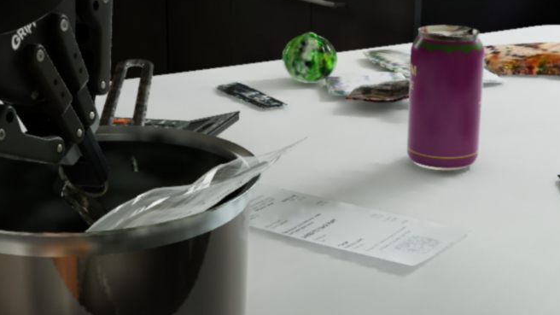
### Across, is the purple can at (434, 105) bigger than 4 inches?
nope

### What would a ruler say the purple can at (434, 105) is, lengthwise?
approximately 5.2 inches

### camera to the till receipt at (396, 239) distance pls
approximately 27.7 inches

